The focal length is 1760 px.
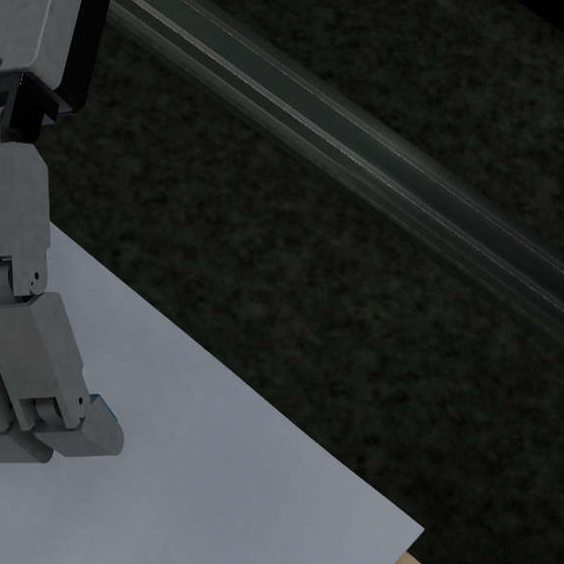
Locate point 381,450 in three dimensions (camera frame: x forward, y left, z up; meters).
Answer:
(1.681, -0.094, -0.160)

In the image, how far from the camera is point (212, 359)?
90.2cm

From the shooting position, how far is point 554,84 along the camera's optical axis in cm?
198.5

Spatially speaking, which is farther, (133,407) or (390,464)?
(390,464)

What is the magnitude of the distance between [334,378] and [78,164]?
34.8cm

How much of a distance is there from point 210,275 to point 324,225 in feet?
0.459

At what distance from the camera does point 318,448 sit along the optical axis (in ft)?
2.900

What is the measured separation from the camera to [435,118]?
1.926 meters

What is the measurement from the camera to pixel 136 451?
2.836ft

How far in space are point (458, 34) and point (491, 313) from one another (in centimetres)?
37.6

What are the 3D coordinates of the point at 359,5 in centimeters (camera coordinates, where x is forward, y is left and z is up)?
(200.0, -8.8, 31.5)

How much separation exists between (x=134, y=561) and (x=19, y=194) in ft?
0.728

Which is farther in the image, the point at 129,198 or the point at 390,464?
the point at 129,198

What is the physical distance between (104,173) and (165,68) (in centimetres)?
16.1

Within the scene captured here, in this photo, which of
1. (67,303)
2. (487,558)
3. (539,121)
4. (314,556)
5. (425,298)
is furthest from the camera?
(539,121)

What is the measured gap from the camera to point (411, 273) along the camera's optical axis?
1803 millimetres

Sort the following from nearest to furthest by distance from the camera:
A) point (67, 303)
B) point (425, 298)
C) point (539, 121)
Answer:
point (67, 303), point (425, 298), point (539, 121)

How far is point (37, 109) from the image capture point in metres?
0.704

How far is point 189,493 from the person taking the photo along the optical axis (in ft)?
2.813

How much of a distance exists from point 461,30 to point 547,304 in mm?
398

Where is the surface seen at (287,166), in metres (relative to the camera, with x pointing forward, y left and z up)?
(1.851, -0.006, 0.121)

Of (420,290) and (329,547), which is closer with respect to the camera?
(329,547)

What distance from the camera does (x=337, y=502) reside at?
0.869m
